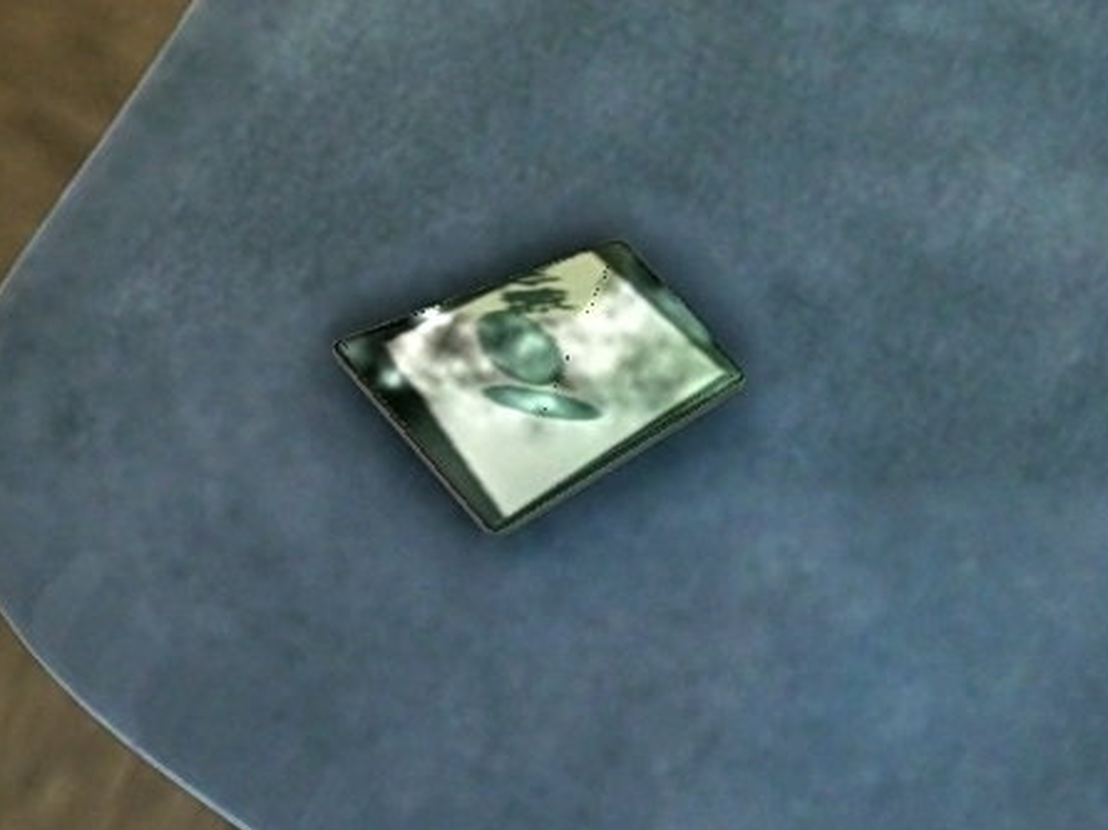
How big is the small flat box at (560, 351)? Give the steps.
Physical size ≈ 4.9 cm
Endpoints: (410, 445), (668, 285)
Apparent size = √((668 - 410)² + (445 - 285)²) = 304 px
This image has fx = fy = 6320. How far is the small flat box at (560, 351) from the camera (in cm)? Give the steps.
Depth = focal length · physical size / apparent size = 6320 · 4.9 / 304 = 101.9 cm
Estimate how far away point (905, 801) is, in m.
1.01
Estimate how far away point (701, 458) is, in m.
1.02
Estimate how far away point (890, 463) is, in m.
1.02
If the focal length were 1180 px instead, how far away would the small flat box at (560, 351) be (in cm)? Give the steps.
Depth = focal length · physical size / apparent size = 1180 · 4.9 / 304 = 19.0 cm
